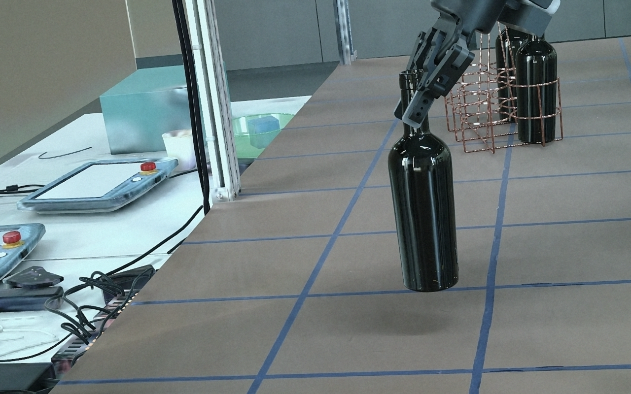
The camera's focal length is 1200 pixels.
### Could you check which is nearer to the camera, the black wine bottle at column 426, row 248 or the copper wire wine basket at column 507, row 99? Use a full sentence.
In this photo, of the black wine bottle at column 426, row 248 and the copper wire wine basket at column 507, row 99, the one closer to the camera is the black wine bottle.

### Could you check which is nearer to the camera, pixel column 566, row 302 or pixel column 154, row 99? Use a full sentence.
In this photo, of pixel column 566, row 302 and pixel column 154, row 99, the one closer to the camera is pixel column 566, row 302.

### Could you check which is nearer to the camera, pixel column 282, row 319 or pixel column 596, row 53? Use a full sentence.
In this photo, of pixel column 282, row 319 and pixel column 596, row 53, the one closer to the camera is pixel column 282, row 319.

### Could you check which is nearer to the camera, pixel column 154, row 332 or pixel column 346, row 117? Use a full sentence.
In this photo, of pixel column 154, row 332 and pixel column 346, row 117, the one closer to the camera is pixel column 154, row 332.

### What's the depth to pixel column 233, row 320? A rough figure will do. Use a full sentence.
Looking through the camera, pixel column 233, row 320 is about 5 feet away.

### Now find how far the copper wire wine basket at column 507, row 99 is from the black wine bottle at column 426, row 248. A rough figure will do. Use a full sentence.
The copper wire wine basket at column 507, row 99 lies at a distance from the black wine bottle at column 426, row 248 of about 3 feet.

### Q: distance between pixel column 282, row 319 and pixel column 154, row 99? A rough figure will do. Use a full sentence.
Taking depth into account, pixel column 282, row 319 and pixel column 154, row 99 are 4 feet apart.

